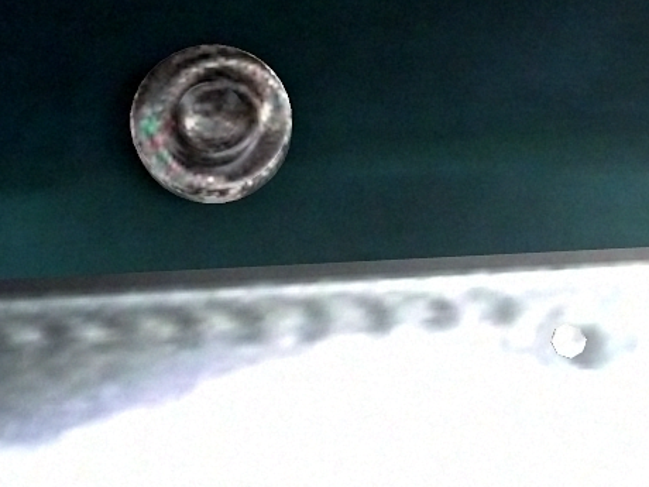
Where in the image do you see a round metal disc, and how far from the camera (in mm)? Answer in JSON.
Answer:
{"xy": [216, 116], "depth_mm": 227}

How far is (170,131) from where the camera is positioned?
22.4 centimetres

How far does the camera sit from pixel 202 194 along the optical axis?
0.732ft

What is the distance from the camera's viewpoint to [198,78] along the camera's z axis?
0.227 m

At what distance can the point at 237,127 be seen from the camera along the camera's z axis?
0.225m

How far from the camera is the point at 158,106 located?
22.7cm

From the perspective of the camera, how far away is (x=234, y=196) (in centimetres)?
22.7

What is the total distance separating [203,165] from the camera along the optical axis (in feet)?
0.733
